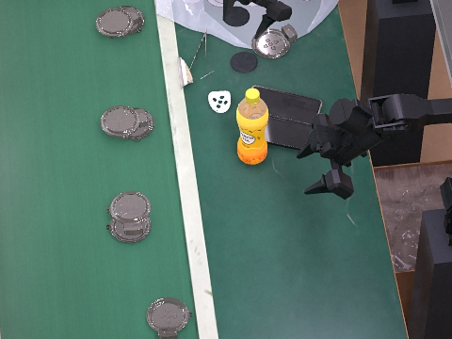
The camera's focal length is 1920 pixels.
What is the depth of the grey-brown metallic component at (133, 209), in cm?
439.6
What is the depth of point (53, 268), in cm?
416.0
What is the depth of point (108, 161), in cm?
432.7
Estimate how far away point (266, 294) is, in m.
4.083
